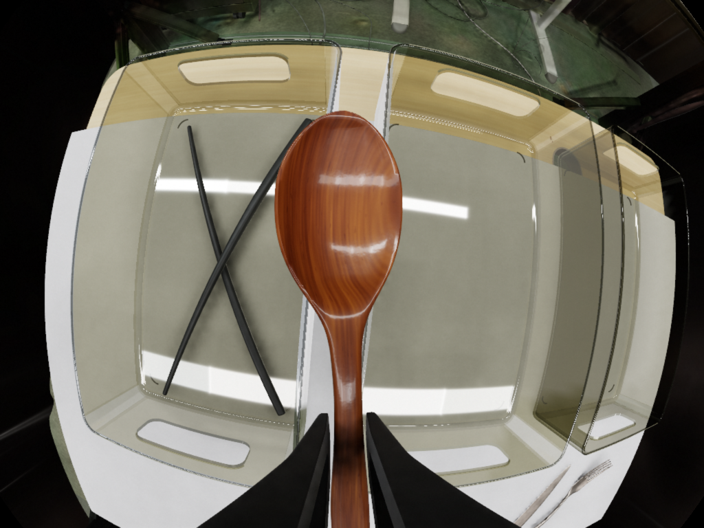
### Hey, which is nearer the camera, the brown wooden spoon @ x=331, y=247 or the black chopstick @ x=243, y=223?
the brown wooden spoon

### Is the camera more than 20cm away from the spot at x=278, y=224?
no

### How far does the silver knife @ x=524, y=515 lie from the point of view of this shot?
8.2in

